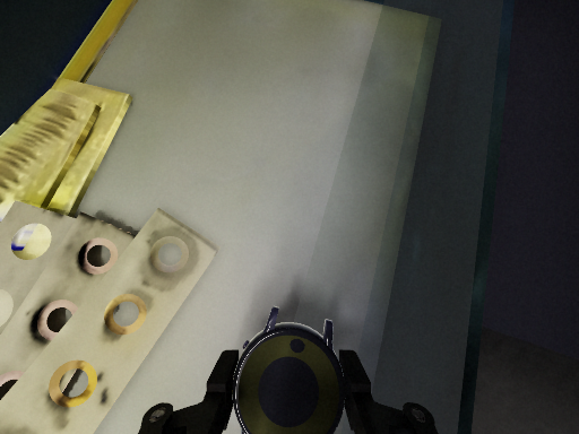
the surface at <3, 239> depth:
12.7 cm
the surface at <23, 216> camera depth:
13.0 cm
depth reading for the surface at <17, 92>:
17.5 cm
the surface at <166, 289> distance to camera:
12.6 cm
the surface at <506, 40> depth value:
17.6 cm
